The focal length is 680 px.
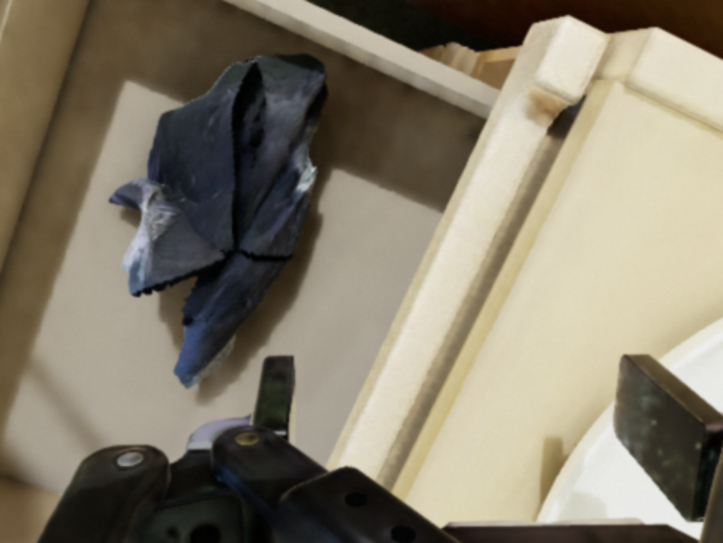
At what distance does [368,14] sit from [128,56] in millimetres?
591

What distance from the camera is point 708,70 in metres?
0.214

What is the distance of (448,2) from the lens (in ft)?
2.332

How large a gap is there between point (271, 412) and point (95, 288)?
0.302 m

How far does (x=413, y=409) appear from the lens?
0.932 feet

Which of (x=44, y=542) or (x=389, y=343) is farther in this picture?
(x=389, y=343)

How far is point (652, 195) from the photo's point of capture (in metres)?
0.229

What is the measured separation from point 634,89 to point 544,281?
68mm

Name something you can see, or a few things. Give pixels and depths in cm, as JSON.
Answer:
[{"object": "crumpled dark cloth", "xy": [207, 195], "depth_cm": 33.9}]

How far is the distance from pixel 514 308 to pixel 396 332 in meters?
0.058

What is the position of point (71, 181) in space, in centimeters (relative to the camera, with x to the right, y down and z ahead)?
(-16.3, -5.0, 38.2)

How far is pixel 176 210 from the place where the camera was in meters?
0.345

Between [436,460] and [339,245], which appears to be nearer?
[436,460]

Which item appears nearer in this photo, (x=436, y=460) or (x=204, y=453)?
(x=204, y=453)

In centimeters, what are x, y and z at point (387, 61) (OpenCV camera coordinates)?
(1.1, -9.0, 29.1)

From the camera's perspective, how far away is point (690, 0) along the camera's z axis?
0.401 m

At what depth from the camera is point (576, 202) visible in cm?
22.8

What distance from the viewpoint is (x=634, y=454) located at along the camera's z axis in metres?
0.159
